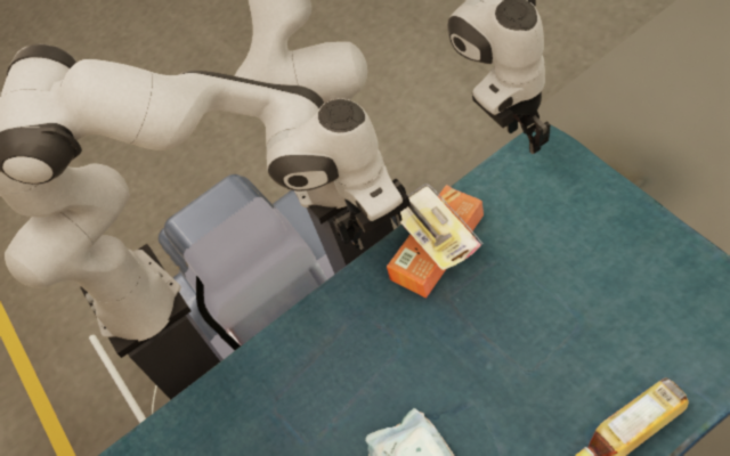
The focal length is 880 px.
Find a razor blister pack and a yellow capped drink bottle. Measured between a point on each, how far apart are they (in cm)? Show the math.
Razor blister pack: at (445, 246), depth ≈ 171.2 cm
Yellow capped drink bottle: at (660, 407), depth ≈ 148.9 cm
Gap across the image ≈ 43.6 cm
Depth gap = 171.2 − 148.9 = 22.3 cm
Straight-line distance = √(gap across the image² + depth gap²) = √(43.6² + 22.3²) = 49.0 cm
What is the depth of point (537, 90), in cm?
157.8
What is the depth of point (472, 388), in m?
1.635
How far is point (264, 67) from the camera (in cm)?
160.5
